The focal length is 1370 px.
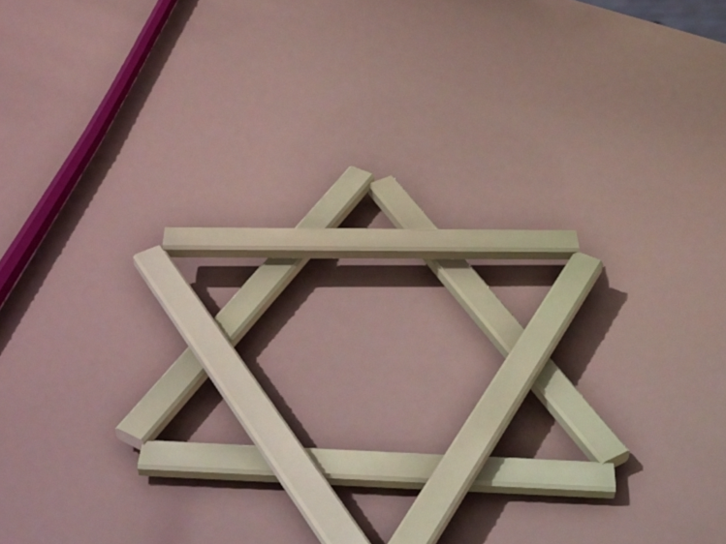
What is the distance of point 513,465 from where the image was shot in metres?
0.184

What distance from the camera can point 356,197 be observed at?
221 millimetres

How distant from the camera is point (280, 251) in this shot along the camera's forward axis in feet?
0.679

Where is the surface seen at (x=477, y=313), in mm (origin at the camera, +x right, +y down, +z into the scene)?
(17, 6, 204)

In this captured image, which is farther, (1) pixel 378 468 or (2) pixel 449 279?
(2) pixel 449 279

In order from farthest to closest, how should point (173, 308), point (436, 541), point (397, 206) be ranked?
1. point (397, 206)
2. point (173, 308)
3. point (436, 541)

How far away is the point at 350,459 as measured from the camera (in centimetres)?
18.5

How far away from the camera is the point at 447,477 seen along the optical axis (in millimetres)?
179

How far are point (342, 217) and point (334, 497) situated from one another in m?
0.057

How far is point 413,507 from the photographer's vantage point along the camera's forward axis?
17.5 centimetres

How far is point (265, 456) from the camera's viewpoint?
18.2 cm

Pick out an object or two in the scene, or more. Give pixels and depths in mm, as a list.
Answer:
- wooden stick star (232, 460): 185 mm

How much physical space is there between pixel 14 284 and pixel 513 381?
7.7 cm

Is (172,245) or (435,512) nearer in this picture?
(435,512)

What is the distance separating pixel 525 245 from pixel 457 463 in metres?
0.042

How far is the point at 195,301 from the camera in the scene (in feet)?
0.654

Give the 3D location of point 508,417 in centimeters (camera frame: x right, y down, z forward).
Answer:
(2.0, 2.0, 18.6)
